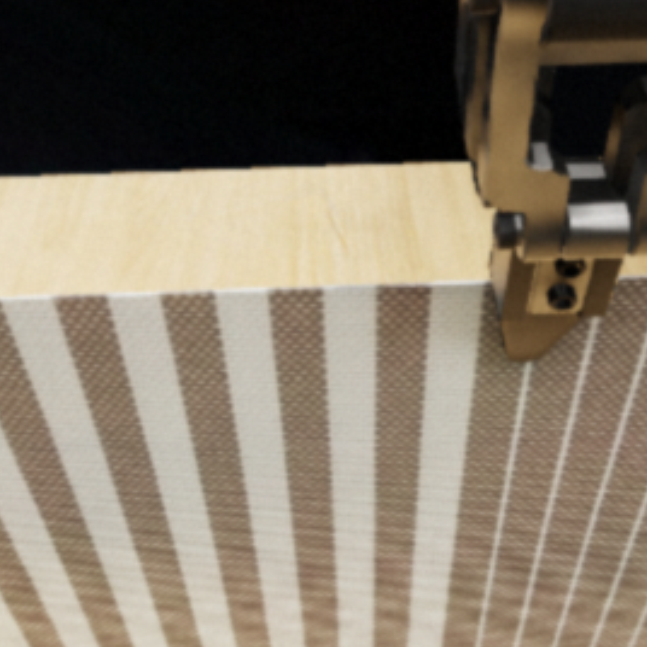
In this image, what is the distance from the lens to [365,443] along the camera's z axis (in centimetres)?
25.3

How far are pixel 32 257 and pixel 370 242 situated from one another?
0.698ft

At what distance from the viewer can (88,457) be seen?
256mm

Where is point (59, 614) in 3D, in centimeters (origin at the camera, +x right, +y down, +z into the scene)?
(-8.3, 8.9, 32.6)

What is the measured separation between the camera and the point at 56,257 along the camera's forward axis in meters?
0.617

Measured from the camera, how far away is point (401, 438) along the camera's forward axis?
0.251 m

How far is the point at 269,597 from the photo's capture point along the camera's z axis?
31.9 cm

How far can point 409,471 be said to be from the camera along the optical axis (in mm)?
264

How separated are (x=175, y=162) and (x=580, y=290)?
5.035 ft

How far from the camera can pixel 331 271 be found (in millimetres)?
600

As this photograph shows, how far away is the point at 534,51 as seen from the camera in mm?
126

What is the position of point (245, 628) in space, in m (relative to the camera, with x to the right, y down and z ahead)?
(-0.026, 0.096, 0.337)

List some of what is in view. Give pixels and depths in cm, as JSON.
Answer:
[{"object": "striped placemat", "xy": [148, 443], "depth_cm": 25.1}]
